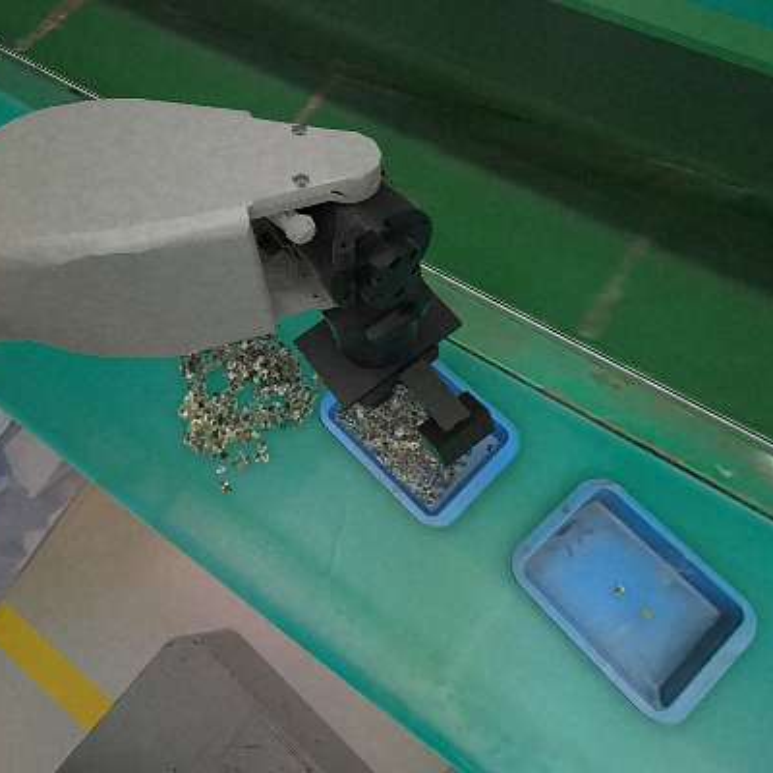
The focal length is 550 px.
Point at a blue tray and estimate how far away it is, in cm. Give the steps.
Position in the image: (692, 630)
Edges: (581, 652), (686, 547)
Apparent size = √((686 - 581)² + (652 - 547)²) = 148 px
Physical size ≈ 11.7 cm
Depth = focal length × physical size / apparent size = 550 × 11.7 / 148 = 43.5 cm
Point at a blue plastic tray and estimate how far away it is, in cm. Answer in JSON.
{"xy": [476, 462], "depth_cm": 49.1}
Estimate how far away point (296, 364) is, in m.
0.537
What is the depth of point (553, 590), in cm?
44.9
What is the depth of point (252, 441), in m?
0.515
